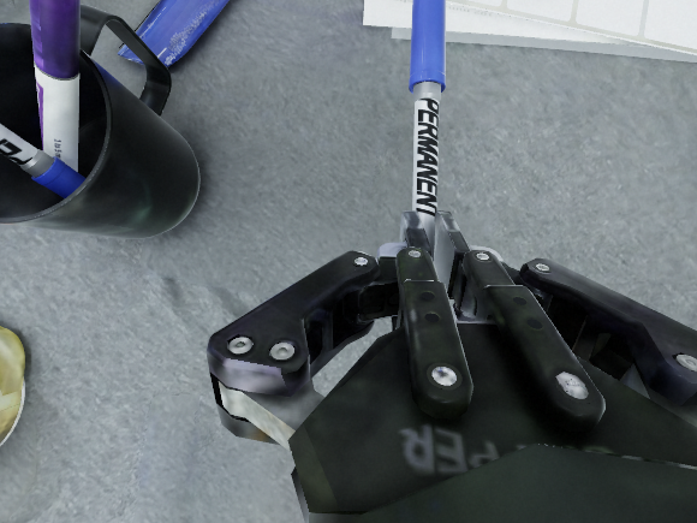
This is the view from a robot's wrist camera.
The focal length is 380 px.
Q1. What distance is the purple marker at (53, 96) from the camera at? Give it in cm.
A1. 16.4 centimeters

Q2. Roughly how far is the blue box cutter at (194, 0) from the purple marker at (53, 96) in the actual scene? Give it in cm.
A2. 14.2 centimeters

Q3. Which of the two, the point at (321, 275) or the point at (693, 164), is further from the camera?
A3. the point at (693, 164)

Q4. From the camera's point of view, is the blue box cutter at (194, 0) more than 10 centimeters away? Reply YES or NO.
A4. YES

Q5. camera-to-olive ribbon spool at (5, 367) minus camera-to-point at (615, 375)? Give it in cm.
A5. 14.5 centimeters

Q6. If I'm looking through this camera, how far away is the point at (359, 487)? Give it in cm.
A6. 6.1 centimeters

Q7. Need to know the nearer one: the point at (58, 180) or the point at (95, 110).
A7. the point at (58, 180)

Q8. What is the depth value of the point at (674, 432)? Give it in cm.
A8. 7.1 centimeters

